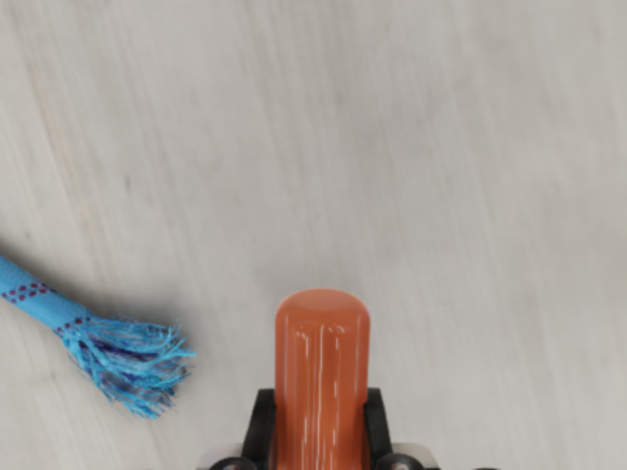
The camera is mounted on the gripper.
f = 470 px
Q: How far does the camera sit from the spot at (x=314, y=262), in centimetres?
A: Around 19.1 cm.
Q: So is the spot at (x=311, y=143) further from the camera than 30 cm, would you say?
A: No.
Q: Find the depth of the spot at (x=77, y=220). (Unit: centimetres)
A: It's 19.2 cm away.
